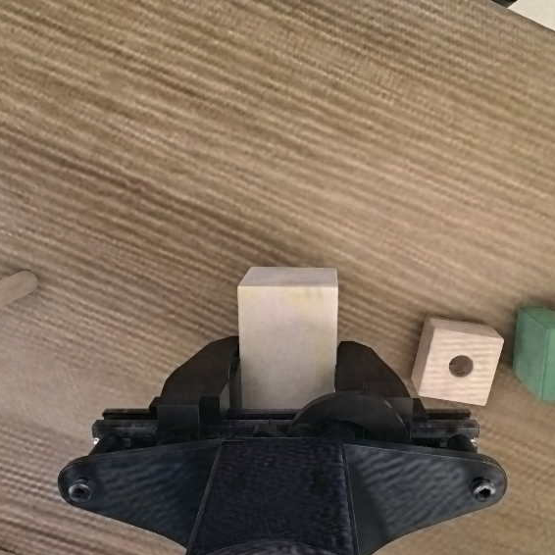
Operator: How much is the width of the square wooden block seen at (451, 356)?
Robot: It's about 3.2 centimetres across.
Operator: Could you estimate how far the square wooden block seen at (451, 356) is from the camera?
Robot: The depth is 20.4 centimetres.
